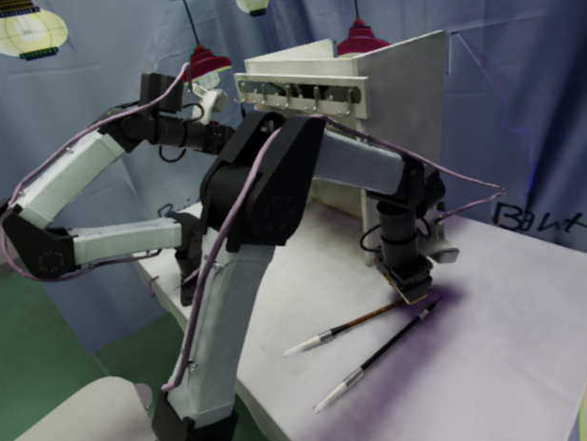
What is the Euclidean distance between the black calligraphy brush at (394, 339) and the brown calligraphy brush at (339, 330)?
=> about 9.1 centimeters
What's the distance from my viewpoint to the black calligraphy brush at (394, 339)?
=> about 57.7 centimeters
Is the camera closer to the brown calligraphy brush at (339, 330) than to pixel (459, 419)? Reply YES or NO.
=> NO
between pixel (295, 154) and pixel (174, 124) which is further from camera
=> pixel (174, 124)
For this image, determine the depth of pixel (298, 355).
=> about 59.5 centimeters
